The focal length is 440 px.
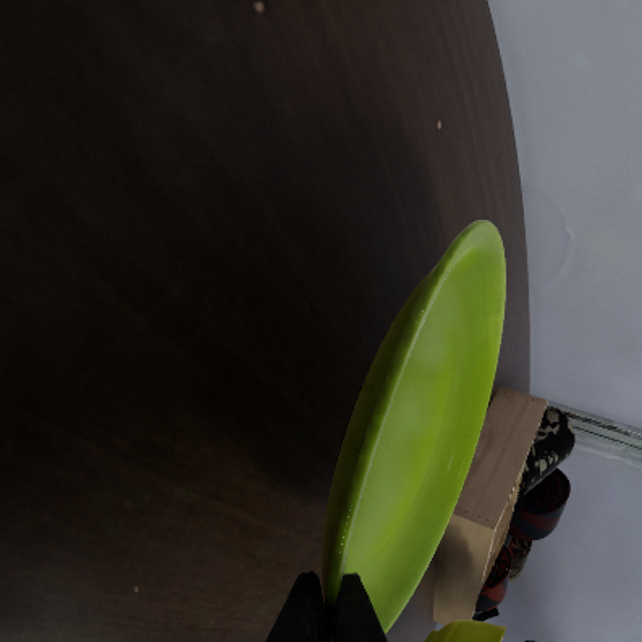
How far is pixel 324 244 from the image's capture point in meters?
0.144

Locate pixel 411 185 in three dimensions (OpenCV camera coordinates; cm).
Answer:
(3.9, -6.1, 18.5)

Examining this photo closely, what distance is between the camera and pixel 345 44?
13.1 centimetres

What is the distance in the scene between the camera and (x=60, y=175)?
0.072 meters

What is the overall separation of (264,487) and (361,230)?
0.098 m

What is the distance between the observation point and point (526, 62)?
28.8cm

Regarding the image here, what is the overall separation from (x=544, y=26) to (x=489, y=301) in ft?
0.846

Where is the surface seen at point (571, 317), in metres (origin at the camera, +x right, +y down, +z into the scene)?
(0.327, -0.015, 0.511)

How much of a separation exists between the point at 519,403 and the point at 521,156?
0.241m

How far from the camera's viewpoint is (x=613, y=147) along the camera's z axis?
30.1 centimetres

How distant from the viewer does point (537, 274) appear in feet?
1.597

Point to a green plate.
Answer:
(430, 400)

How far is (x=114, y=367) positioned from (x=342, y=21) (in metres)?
0.129

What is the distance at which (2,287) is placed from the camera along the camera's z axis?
0.218 ft

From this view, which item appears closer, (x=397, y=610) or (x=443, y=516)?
(x=397, y=610)

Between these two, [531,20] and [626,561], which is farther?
[626,561]

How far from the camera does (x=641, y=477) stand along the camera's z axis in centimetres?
58.7

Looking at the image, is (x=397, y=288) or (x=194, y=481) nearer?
(x=194, y=481)
